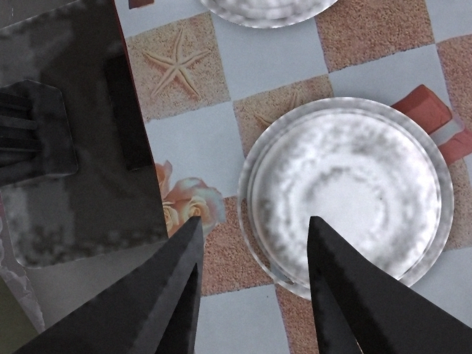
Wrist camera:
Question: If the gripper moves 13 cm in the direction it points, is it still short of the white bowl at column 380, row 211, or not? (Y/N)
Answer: N

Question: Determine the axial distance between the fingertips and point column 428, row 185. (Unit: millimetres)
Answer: 82

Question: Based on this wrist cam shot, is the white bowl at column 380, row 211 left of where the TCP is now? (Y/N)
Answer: N

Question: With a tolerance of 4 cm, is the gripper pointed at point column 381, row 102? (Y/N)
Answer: N

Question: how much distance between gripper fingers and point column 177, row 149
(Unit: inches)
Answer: 6.4

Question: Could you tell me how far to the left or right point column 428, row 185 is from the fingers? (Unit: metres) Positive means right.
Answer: 0.096

